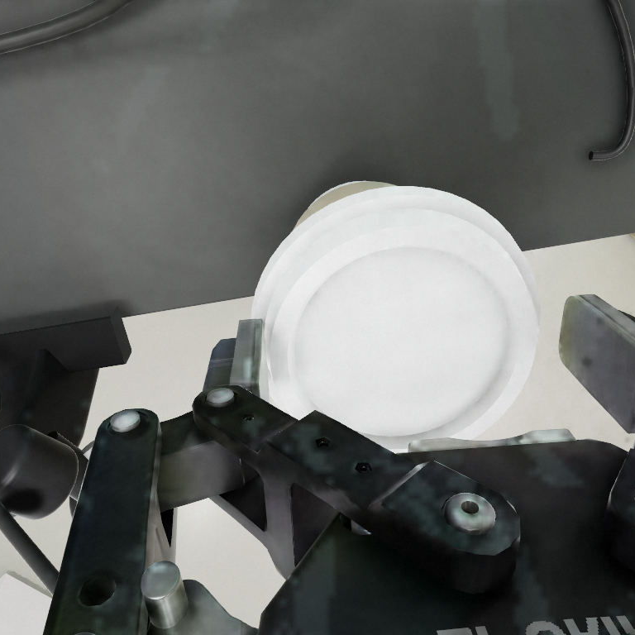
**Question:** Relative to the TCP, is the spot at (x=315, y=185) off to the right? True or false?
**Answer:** false

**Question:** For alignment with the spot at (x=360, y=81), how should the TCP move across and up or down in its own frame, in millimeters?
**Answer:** 4 to the left, 64 up

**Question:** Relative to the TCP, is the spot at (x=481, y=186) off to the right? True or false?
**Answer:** true

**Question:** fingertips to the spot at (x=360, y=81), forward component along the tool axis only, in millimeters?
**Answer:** 89

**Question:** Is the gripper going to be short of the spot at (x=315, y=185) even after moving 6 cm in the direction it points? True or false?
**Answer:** true

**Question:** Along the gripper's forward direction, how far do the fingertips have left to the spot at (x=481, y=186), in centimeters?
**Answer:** 8.7

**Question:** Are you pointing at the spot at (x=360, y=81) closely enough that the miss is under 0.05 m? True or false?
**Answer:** false

